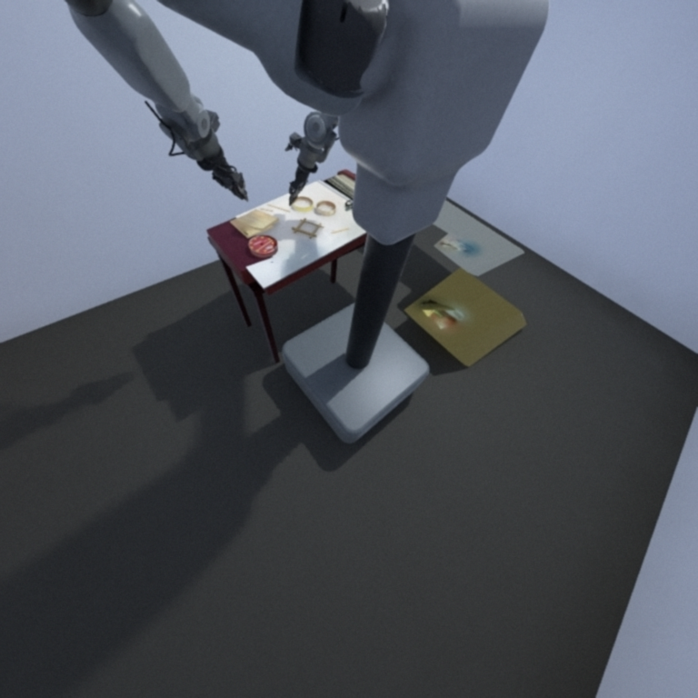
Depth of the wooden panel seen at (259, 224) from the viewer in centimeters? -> 105.2 cm
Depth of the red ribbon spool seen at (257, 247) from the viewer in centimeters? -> 96.8 cm
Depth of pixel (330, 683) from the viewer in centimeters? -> 90.1 cm
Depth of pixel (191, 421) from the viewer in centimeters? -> 130.6 cm
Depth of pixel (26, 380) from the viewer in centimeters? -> 132.7 cm
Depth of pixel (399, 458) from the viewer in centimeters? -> 131.6 cm
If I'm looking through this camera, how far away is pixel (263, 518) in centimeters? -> 112.7 cm
